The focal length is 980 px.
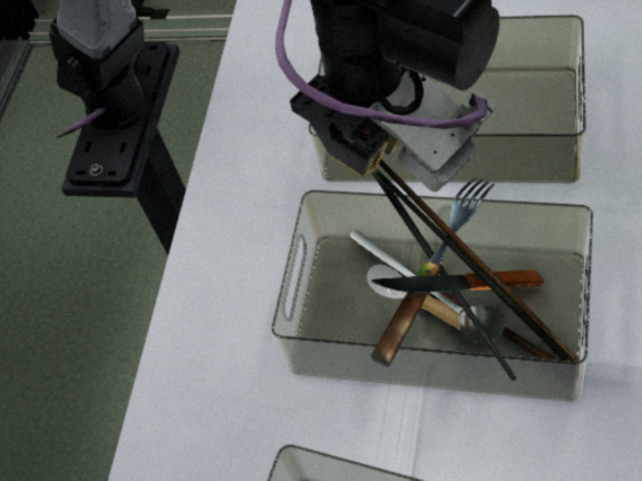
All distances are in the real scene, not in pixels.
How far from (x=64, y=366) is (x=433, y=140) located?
1132 millimetres

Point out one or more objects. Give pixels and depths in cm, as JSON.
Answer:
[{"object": "fork", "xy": [396, 332], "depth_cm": 78.6}, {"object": "knife", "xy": [400, 285], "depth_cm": 76.3}, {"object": "black chopstick", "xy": [415, 228], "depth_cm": 84.2}, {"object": "brown wooden chopstick", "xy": [397, 179], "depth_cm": 81.9}]

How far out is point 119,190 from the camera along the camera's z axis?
102.3 cm

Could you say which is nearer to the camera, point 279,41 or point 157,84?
point 279,41

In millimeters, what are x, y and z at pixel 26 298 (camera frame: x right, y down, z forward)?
(-530, 105, 1764)

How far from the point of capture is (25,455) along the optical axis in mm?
1583

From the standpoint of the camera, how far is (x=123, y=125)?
1.051 metres

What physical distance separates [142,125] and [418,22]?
0.508 metres

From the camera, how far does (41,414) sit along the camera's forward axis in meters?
1.621

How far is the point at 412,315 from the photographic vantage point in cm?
79.2

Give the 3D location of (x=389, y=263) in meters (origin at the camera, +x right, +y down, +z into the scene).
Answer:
(0.064, 0.021, 0.905)

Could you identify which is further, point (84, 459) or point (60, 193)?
point (60, 193)

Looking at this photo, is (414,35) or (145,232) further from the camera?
(145,232)

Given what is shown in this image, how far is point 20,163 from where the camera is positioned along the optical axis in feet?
6.432

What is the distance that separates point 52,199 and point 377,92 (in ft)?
4.343

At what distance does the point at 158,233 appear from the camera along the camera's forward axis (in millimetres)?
1249

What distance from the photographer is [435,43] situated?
24.23 inches

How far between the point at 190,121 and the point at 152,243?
11.55 inches
